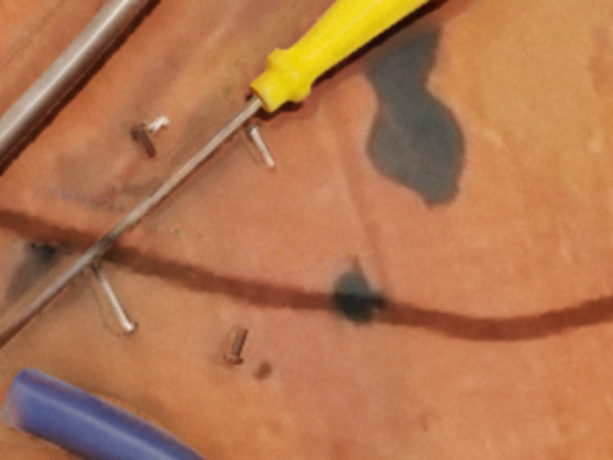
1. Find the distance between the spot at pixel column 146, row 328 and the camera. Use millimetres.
200 mm
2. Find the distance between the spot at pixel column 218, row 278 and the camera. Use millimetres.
204 mm
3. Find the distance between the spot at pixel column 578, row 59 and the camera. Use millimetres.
224 mm
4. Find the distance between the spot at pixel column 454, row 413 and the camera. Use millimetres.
209 mm
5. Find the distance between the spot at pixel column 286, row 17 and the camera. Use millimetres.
214 mm
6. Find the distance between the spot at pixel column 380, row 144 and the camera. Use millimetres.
214 mm
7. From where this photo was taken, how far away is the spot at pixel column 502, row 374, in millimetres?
212 mm
